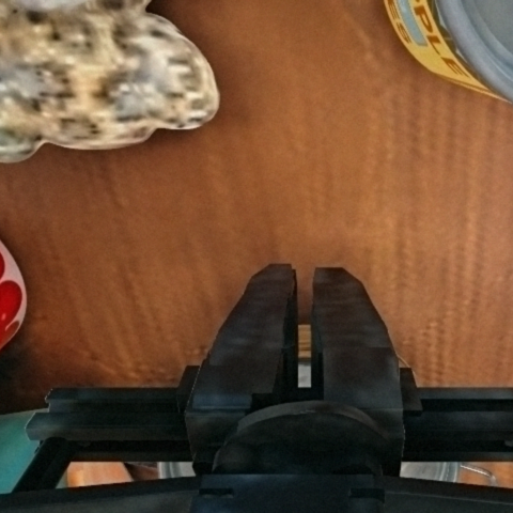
How far left or right of the fingertips is the spot at pixel (378, 279)? Give it in millimetres.
Answer: 24 millimeters right
How should the TCP move, along its own three axes, to reach the spot at pixel (313, 246)? Give it in millimetres.
Answer: 2 millimeters right, 6 millimeters up, 23 millimeters forward
Distance the end effector must still advance to draw even with the spot at pixel (378, 279)? Give it in millimetres.
Answer: approximately 23 millimeters
